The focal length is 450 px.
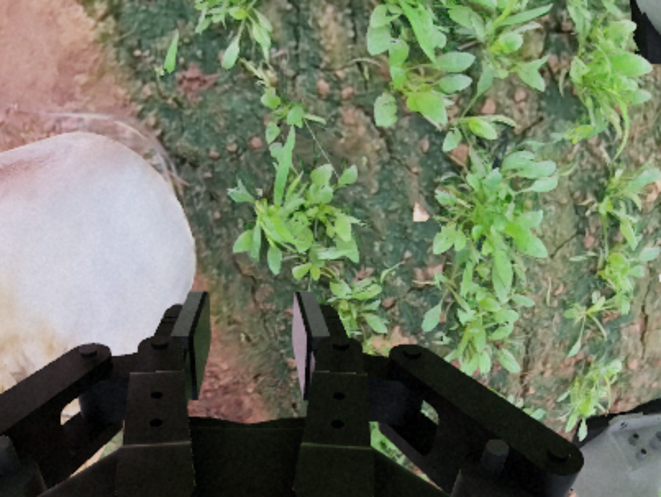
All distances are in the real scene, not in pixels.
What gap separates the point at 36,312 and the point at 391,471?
0.191 m

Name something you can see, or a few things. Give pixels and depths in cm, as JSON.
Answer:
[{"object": "green weed", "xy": [278, 196], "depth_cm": 34.7}]

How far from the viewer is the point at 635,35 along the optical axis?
339 mm

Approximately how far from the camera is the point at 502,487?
0.077 meters

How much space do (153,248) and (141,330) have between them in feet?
0.198

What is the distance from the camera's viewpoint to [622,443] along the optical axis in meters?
0.530

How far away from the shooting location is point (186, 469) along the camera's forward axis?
59 mm

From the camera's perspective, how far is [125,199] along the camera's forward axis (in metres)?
0.285

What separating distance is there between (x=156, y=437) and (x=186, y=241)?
294 mm

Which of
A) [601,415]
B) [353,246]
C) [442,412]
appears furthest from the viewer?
[601,415]

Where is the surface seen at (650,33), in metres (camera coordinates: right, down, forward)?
(0.315, -0.196, 0.320)

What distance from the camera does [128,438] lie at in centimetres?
6.7

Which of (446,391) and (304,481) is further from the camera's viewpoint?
(446,391)

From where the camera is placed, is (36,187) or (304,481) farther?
(36,187)

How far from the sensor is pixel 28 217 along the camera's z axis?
209mm

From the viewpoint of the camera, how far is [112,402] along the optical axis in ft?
0.331

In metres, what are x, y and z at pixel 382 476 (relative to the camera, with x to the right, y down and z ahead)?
(0.011, 0.040, 0.073)

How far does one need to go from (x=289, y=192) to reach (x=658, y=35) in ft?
1.325
